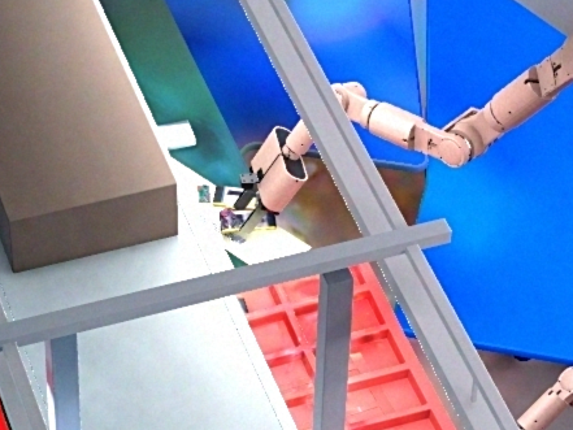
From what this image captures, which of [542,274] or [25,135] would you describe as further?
[542,274]

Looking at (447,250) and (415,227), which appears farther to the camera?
(447,250)

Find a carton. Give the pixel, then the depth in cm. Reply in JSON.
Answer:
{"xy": [30, 138], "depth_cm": 401.5}

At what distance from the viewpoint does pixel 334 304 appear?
3351mm

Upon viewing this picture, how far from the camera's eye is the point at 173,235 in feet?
13.226

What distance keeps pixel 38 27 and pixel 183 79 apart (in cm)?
78.8

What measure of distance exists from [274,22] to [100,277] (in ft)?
1.778

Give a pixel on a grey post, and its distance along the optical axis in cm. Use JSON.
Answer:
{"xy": [329, 309], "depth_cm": 335.6}

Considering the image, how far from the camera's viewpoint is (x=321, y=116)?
366.0 centimetres

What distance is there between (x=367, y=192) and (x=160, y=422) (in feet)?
1.754

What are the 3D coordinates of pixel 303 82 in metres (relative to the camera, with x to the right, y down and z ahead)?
(0.027, -0.215, 3.716)

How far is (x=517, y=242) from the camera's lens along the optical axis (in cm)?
510.9

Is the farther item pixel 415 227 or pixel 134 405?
pixel 134 405

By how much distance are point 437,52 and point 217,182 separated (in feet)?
3.308

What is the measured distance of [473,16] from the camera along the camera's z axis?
5.659m

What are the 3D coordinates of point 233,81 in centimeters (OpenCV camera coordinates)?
(-12.6, -31.6, 542.7)

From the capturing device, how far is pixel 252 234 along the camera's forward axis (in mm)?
4644

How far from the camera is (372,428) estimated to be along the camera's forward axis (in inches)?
167.29

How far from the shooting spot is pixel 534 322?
4.938 meters
